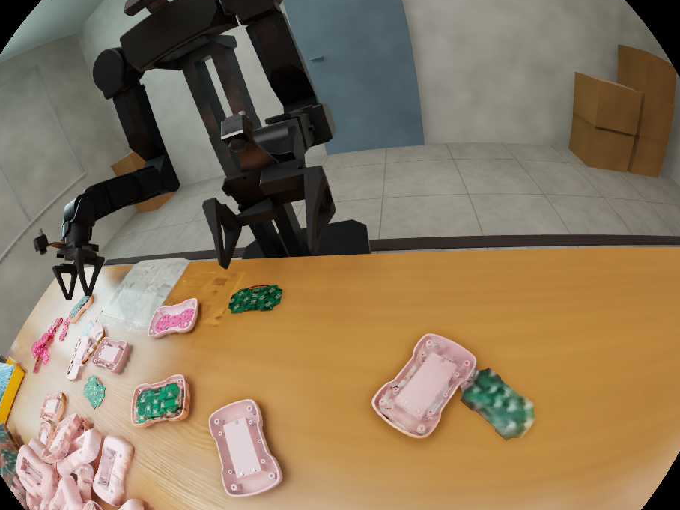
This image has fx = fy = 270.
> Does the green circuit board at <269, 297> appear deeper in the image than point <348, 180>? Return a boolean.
False
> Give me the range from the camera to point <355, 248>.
That's 112.2 centimetres.
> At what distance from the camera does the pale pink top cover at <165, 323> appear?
It's 32.0 centimetres away.
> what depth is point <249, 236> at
About 186.7 centimetres.
